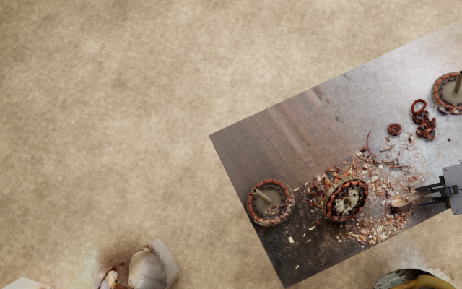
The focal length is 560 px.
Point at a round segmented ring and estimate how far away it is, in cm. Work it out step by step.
Location: (273, 209)
Edge pixels: (270, 177), (270, 226)
Size in pixels = 226 − 177 = 49 px
Real size ≈ 15.5 cm
Depth = focal length × real size ÷ size in pixels = 560 × 15.5 ÷ 49 = 177.1 cm
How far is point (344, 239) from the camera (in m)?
1.726
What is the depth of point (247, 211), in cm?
177.7
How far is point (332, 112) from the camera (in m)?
1.876
